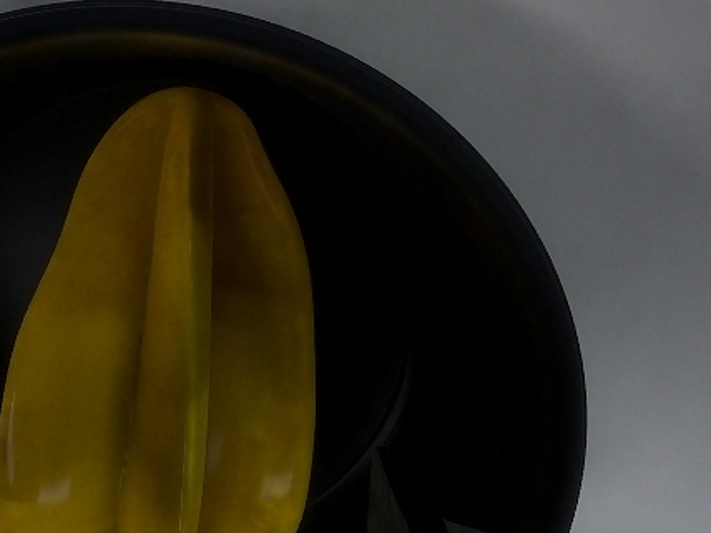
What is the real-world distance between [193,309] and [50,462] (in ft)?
0.159

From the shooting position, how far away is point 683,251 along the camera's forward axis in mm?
245

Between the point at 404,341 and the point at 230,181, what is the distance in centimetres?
8.4

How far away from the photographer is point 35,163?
0.668ft

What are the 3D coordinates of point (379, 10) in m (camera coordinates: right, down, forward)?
(0.005, -0.068, 0.213)

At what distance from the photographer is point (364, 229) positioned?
22.5 centimetres

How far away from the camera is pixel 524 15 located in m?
0.220

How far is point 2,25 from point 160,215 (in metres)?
0.057

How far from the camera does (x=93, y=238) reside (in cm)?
16.3

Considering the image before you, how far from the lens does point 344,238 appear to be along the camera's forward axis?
0.735 feet

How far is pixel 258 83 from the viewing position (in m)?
0.207

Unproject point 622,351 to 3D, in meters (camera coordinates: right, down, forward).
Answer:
(0.078, 0.026, 0.250)

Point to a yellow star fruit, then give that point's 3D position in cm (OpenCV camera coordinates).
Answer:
(180, 392), at (-3.6, 2.6, 15.1)

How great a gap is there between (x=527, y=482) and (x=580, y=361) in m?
0.034

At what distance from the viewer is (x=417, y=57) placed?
8.56 inches
